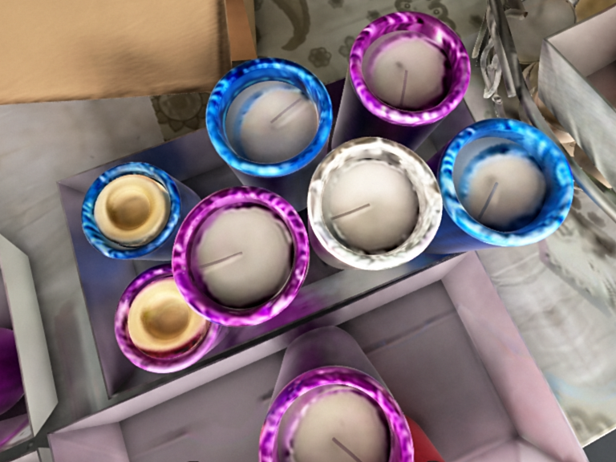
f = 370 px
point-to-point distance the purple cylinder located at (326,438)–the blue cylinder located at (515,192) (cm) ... 11.9
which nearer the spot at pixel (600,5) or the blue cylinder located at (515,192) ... blue cylinder located at (515,192)
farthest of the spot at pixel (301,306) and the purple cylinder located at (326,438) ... spot at pixel (301,306)
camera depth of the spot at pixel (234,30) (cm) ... 21.8
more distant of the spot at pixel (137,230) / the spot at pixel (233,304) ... spot at pixel (137,230)
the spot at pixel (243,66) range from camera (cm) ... 14.4
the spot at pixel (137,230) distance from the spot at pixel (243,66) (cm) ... 10.1
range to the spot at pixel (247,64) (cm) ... 14.4
